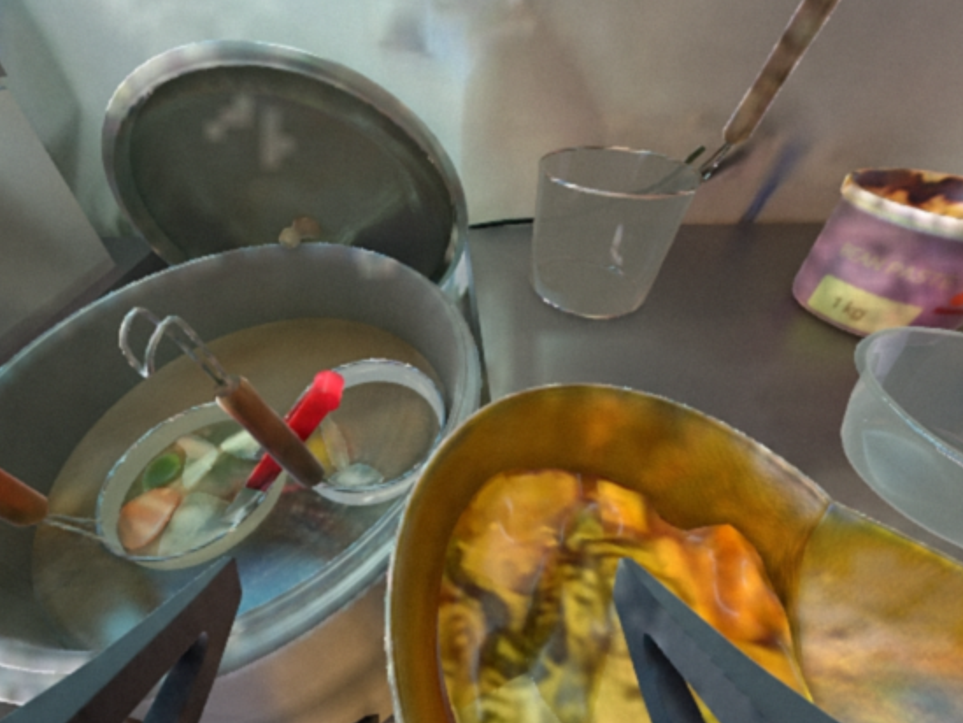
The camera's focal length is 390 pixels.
<question>Need to align with the spot at (276, 90): what's my horizontal and vertical correction in m? Round it.</question>
<answer>Move 0.16 metres left and 0.19 metres up to align with the spot at (276, 90).</answer>
<question>Is the strainer seen at (249, 406) left or right of the robot hand?</question>
<answer>The strainer seen at (249, 406)? left.</answer>
<question>In order to align with the spot at (227, 478), should the arm translate left or right?</question>
<answer>Left for the spot at (227, 478).</answer>
<question>In this wrist-cam shot, is the spot at (30, 506) right of the fingers?</question>
<answer>No</answer>
<question>Along the approach direction, how far is the strainer seen at (249, 406) past the fingertips in m? Round it.</question>
<answer>0.11 metres along the approach axis.</answer>
